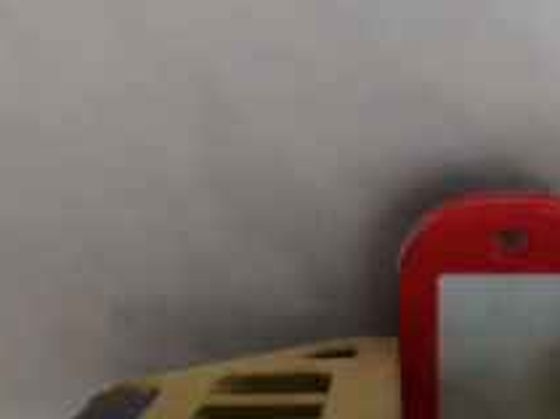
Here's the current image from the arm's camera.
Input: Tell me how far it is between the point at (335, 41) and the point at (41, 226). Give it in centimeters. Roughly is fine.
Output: about 4 centimeters
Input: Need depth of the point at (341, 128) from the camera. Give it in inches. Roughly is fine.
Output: about 8 inches
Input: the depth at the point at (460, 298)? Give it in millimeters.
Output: about 189 millimeters
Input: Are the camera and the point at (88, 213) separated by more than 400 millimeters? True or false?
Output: false
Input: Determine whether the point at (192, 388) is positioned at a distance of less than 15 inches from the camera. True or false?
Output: true
